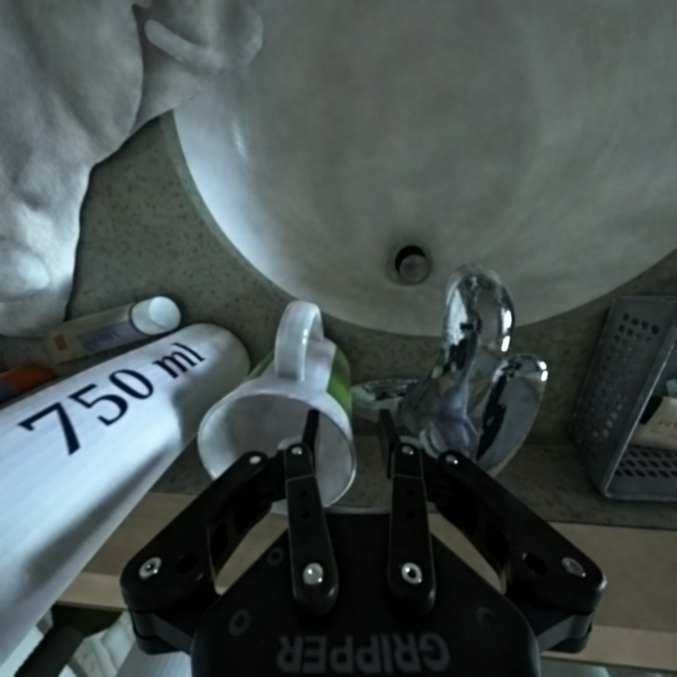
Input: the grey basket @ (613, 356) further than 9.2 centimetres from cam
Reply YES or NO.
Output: YES
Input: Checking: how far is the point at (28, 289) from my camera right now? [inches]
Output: Around 8.7 inches.
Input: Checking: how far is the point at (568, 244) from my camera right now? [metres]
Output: It's about 0.287 metres away.
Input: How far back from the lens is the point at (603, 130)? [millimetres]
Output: Close to 259 millimetres.
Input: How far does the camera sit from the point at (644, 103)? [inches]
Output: 9.3 inches from the camera.
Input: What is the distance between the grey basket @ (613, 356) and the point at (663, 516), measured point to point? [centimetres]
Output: Best guess: 12.1 centimetres.
